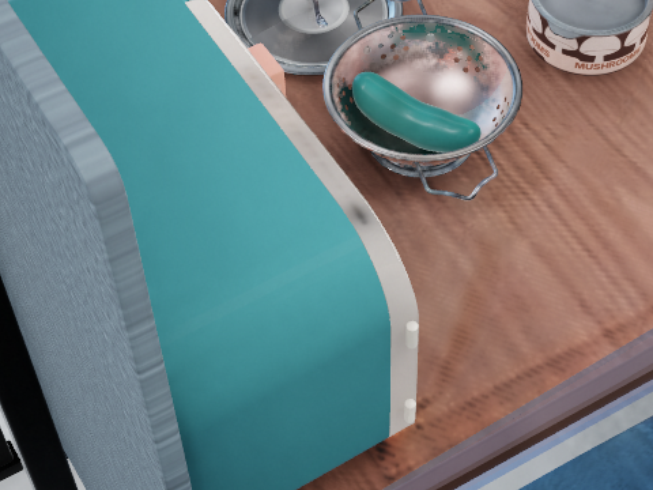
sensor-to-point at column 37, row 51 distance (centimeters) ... 35.5
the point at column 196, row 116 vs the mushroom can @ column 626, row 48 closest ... point at column 196, row 116
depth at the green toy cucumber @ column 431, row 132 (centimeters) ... 70.5
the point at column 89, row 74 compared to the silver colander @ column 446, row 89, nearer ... point at column 89, row 74
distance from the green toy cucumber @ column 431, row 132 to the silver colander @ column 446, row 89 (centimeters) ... 4.8
